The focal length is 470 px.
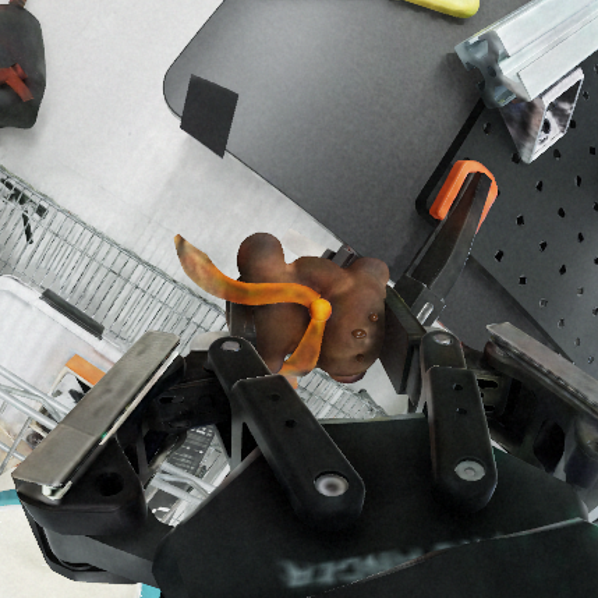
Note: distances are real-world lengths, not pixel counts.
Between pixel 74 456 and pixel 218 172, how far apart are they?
0.933 m

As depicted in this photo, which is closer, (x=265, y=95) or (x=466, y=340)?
(x=265, y=95)

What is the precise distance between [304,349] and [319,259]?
0.102 ft

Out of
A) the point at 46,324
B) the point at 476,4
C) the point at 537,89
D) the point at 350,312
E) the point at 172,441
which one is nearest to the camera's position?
the point at 172,441

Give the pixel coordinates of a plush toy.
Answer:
(310,294)

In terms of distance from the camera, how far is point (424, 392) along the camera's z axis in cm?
11.2

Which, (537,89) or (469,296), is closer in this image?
(537,89)

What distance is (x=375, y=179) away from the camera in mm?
243

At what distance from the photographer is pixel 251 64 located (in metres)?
0.212

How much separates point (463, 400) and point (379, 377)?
1.099 meters

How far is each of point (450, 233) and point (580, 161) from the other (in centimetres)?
12.6

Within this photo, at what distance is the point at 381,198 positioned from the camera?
0.246m

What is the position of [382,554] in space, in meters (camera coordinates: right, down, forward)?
(0.015, 0.041, 0.069)

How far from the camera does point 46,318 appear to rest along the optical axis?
0.643 m

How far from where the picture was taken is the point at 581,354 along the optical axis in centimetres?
29.6

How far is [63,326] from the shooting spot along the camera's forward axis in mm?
647

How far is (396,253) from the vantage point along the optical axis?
0.840 ft

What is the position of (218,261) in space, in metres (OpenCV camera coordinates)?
(-0.173, -0.081, 1.001)
